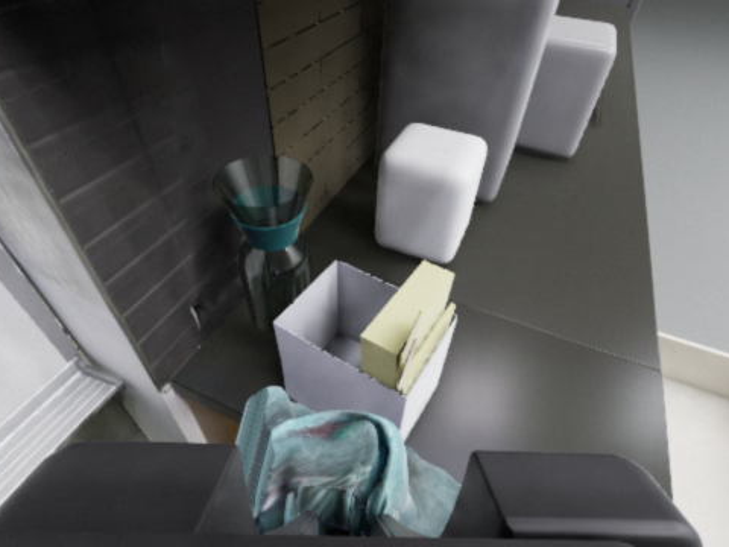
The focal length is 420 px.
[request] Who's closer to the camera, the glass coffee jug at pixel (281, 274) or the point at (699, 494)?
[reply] The glass coffee jug at pixel (281, 274).
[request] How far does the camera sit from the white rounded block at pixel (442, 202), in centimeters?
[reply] About 63.8 cm.
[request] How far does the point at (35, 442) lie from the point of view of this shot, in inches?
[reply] About 20.5 in.
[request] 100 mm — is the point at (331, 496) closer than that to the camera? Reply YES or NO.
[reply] NO.
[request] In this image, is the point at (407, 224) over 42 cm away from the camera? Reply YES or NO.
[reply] YES.
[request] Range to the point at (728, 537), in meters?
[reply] About 0.599 m.
